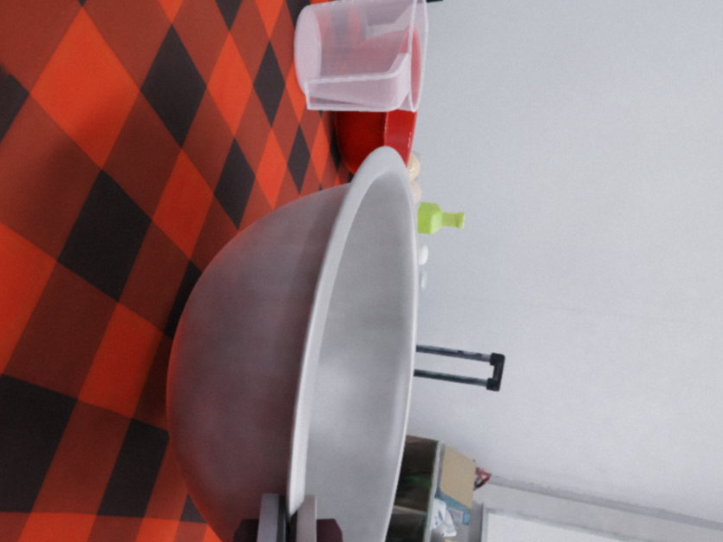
In the pointing direction, the distance still to close between the jaws and the clear measuring jug is 25.4cm.
To center the clear measuring jug on the tool axis, the gripper moves 5.0cm to the right and 16.3cm up.
